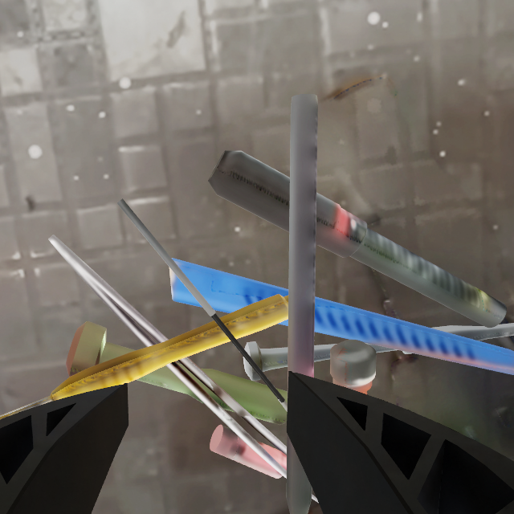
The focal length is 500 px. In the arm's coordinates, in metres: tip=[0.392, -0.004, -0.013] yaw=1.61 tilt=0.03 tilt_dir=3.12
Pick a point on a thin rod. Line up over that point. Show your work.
Thin rod: at (198, 297)
Where the gripper would land: (203, 332)
Offset right in the image ≈ -0.001 m
Offset up in the image ≈ 0.013 m
Image right, in the arm's axes = (cos(yaw), sin(yaw)) = (cos(1.61), sin(1.61)) = (-0.039, 0.999)
Image up, in the arm's axes = (-sin(yaw), cos(yaw)) = (-0.999, -0.039)
Move = offset right × image right + offset up × image up = -0.001 × (-0.039, 0.999) + 0.013 × (-0.999, -0.039) = (-0.013, -0.002) m
Goal = tip + move = (0.392, -0.004) + (-0.013, -0.002) = (0.379, -0.006) m
Length of the move = √((-0.013)² + (-0.002)²) = 0.013 m
Lined up already (within 0.02 m)? 0.013 < 0.02, so yes
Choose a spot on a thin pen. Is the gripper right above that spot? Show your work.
Thin pen: at (307, 133)
Where the gripper would land: (203, 332)
Offset right in the image ≈ 0.034 m
Offset up in the image ≈ 0.065 m
Image right, in the arm's axes = (cos(yaw), sin(yaw)) = (cos(1.61), sin(1.61)) = (-0.039, 0.999)
Image up, in the arm's axes = (-sin(yaw), cos(yaw)) = (-0.999, -0.039)
Move = offset right × image right + offset up × image up = 0.034 × (-0.039, 0.999) + 0.065 × (-0.999, -0.039) = (-0.066, 0.031) m
Goal = tip + move = (0.392, -0.004) + (-0.066, 0.031) = (0.326, 0.027) m
Length of the move = √((-0.066)² + 0.031²) = 0.073 m
Lined up (within 0.02 m)? 0.073 ≥ 0.02, so no
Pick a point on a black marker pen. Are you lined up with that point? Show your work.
Black marker pen: at (429, 275)
Where the gripper would land: (203, 332)
Offset right in the image ≈ 0.080 m
Offset up in the image ≈ 0.017 m
Image right, in the arm's axes = (cos(yaw), sin(yaw)) = (cos(1.61), sin(1.61)) = (-0.039, 0.999)
Image up, in the arm's axes = (-sin(yaw), cos(yaw)) = (-0.999, -0.039)
Move = offset right × image right + offset up × image up = 0.080 × (-0.039, 0.999) + 0.017 × (-0.999, -0.039) = (-0.020, 0.079) m
Goal = tip + move = (0.392, -0.004) + (-0.020, 0.079) = (0.372, 0.075) m
Length of the move = √((-0.020)² + 0.079²) = 0.081 m
Lined up (within 0.02 m)? 0.081 ≥ 0.02, so no
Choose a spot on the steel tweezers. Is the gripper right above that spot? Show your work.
Steel tweezers: at (120, 305)
Where the gripper would land: (203, 332)
Offset right in the image ≈ -0.029 m
Offset up in the image ≈ 0.007 m
Image right, in the arm's axes = (cos(yaw), sin(yaw)) = (cos(1.61), sin(1.61)) = (-0.039, 0.999)
Image up, in the arm's axes = (-sin(yaw), cos(yaw)) = (-0.999, -0.039)
Move = offset right × image right + offset up × image up = -0.029 × (-0.039, 0.999) + 0.007 × (-0.999, -0.039) = (-0.006, -0.029) m
Goal = tip + move = (0.392, -0.004) + (-0.006, -0.029) = (0.386, -0.033) m
Length of the move = √((-0.006)² + (-0.029)²) = 0.030 m
Lined up (within 0.02 m)? 0.030 ≥ 0.02, so no
